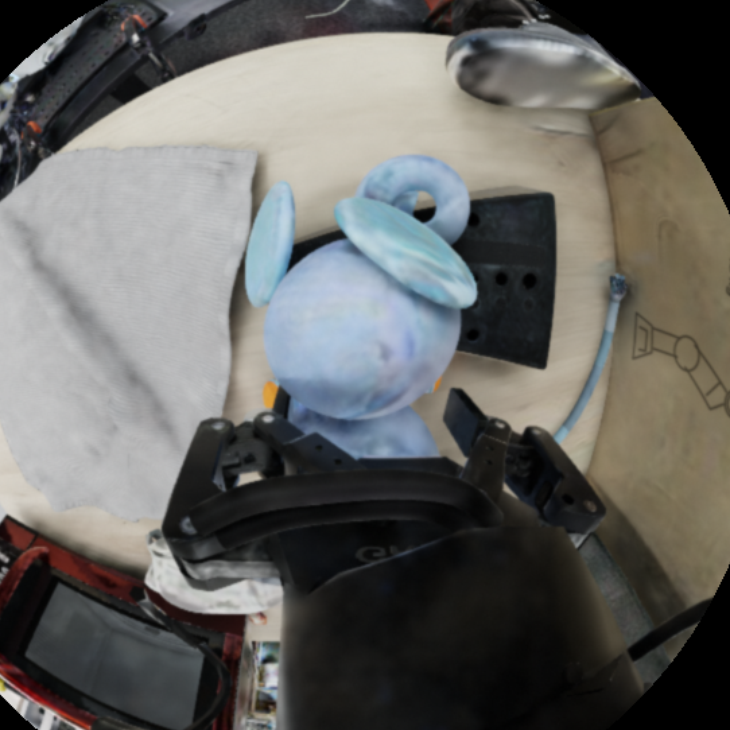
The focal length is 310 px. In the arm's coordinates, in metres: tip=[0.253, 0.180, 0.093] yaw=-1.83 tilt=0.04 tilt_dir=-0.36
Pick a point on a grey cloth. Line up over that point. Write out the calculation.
Grey cloth: pixel (123, 356)
Spot straight below the gripper: (368, 385)
Error right in the image ≈ -0.198 m
Error up in the image ≈ -0.006 m (measured parallel to the ground, though from here the point appears above the landing spot)
Image right, in the arm's axes = (cos(yaw), sin(yaw)) = (cos(-1.83), sin(-1.83)) = (-0.256, -0.967)
Image up, in the arm's axes = (-sin(yaw), cos(yaw)) = (0.967, -0.256)
Move = error right × image right + error up × image up = -0.198 × (-0.256, -0.967) + (-0.006) × (0.967, -0.256) = (0.045, 0.193) m
Target = tip + move = (0.253, 0.180) + (0.045, 0.193) = (0.298, 0.373) m
Distance to move = √(0.045² + 0.193²) = 0.198 m
Lined up to begin with (within 0.02 m)? 0.198 ≥ 0.02, so no
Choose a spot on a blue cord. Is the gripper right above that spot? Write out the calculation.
Blue cord: pixel (617, 294)
Spot straight below the gripper: (368, 385)
Error right in the image ≈ 0.259 m
Error up in the image ≈ 0.091 m
Image right, in the arm's axes = (cos(yaw), sin(yaw)) = (cos(-1.83), sin(-1.83)) = (-0.256, -0.967)
Image up, in the arm's axes = (-sin(yaw), cos(yaw)) = (0.967, -0.256)
Move = error right × image right + error up × image up = 0.259 × (-0.256, -0.967) + 0.091 × (0.967, -0.256) = (0.022, -0.274) m
Target = tip + move = (0.253, 0.180) + (0.022, -0.274) = (0.275, -0.094) m
Distance to move = √(0.022² + (-0.274)²) = 0.275 m
Lined up (within 0.02 m)? 0.275 ≥ 0.02, so no
